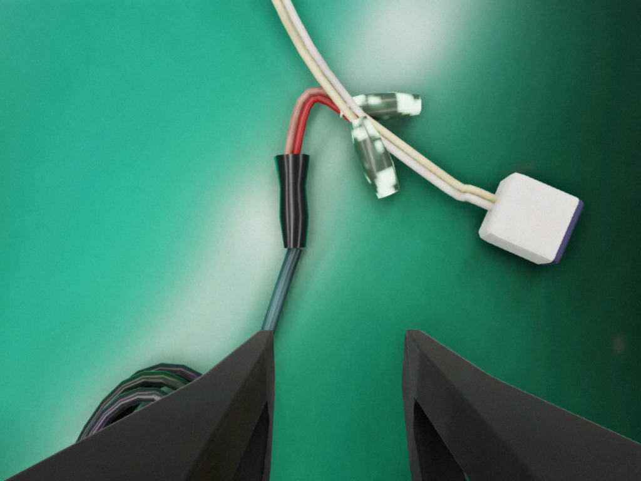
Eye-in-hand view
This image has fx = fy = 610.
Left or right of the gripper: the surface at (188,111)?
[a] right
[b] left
[b]
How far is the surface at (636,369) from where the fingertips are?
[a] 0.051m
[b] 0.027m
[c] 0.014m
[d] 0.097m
[d]
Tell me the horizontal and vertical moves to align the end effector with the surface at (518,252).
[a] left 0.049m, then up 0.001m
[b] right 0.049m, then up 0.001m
[b]
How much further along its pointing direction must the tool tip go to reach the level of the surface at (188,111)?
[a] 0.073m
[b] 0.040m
[a]
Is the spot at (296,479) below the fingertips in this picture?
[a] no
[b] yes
[b]
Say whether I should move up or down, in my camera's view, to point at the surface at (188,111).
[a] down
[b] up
[b]
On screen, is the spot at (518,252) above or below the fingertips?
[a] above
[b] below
[a]
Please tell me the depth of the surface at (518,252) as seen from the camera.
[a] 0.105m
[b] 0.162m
[b]
